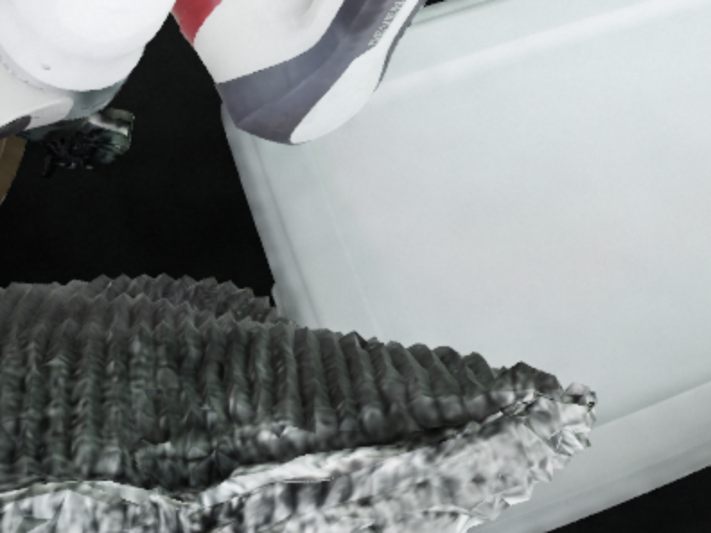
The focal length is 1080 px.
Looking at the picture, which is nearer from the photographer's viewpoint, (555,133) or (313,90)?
(313,90)

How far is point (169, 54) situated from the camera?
99.8cm

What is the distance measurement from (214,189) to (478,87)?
254 mm

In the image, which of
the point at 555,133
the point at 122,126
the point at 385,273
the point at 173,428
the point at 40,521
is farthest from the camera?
the point at 555,133

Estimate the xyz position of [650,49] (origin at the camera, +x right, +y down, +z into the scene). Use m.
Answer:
(0.250, -0.183, 0.899)

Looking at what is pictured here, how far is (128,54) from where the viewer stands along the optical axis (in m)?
0.60

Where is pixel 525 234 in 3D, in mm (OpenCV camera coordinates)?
(133, -25, 842)

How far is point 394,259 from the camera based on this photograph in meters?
0.82

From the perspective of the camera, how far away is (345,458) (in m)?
0.40

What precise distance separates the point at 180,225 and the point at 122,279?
359 mm

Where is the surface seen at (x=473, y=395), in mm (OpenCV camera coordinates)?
(45, 49, 411)

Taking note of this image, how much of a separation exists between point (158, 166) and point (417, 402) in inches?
23.61

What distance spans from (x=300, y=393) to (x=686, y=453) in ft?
1.49

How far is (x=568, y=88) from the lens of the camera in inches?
34.65

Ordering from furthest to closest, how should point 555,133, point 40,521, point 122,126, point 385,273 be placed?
point 555,133
point 385,273
point 122,126
point 40,521

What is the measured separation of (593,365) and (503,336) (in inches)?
2.82

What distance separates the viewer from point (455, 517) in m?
0.42

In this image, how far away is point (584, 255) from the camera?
2.768 feet

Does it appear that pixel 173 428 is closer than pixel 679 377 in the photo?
Yes

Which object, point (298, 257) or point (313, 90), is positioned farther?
point (298, 257)

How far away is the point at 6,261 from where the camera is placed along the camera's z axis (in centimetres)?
91.5

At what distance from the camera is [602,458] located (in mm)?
781

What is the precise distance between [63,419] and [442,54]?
53.3 cm
